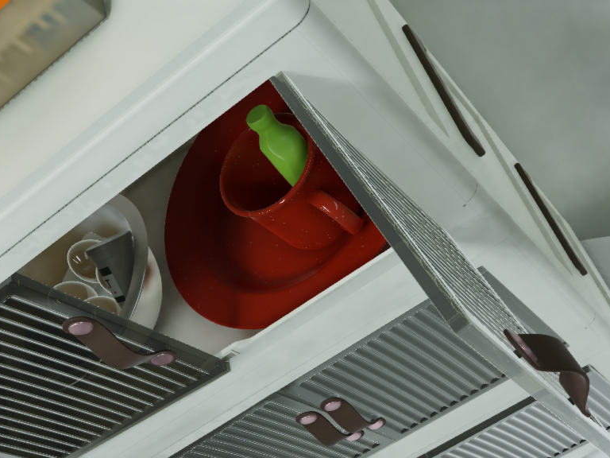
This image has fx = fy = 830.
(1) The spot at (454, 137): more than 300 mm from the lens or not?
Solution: yes
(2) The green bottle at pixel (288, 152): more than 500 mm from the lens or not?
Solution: yes
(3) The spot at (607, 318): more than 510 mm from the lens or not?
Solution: yes
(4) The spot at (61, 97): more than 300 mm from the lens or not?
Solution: yes
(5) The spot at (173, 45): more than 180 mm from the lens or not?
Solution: yes
